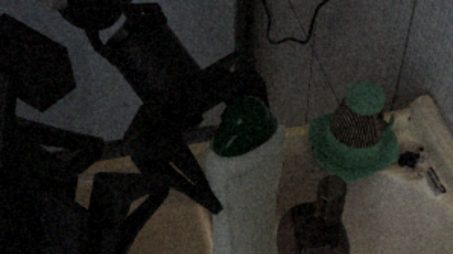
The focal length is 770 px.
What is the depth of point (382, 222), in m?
1.002
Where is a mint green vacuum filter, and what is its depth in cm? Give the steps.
Position in the image: (351, 134)
Edges: (311, 149), (393, 116)
Span in pixels = sqrt((393 - 311)^2 + (149 - 116)^2) = 88 px
True span: about 11.2 cm
Depth = focal length * true span / span in pixels = 770 * 11.2 / 88 = 98.0 cm
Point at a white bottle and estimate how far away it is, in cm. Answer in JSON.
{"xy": [239, 151], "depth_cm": 58.9}
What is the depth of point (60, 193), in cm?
37.7
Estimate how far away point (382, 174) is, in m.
0.971
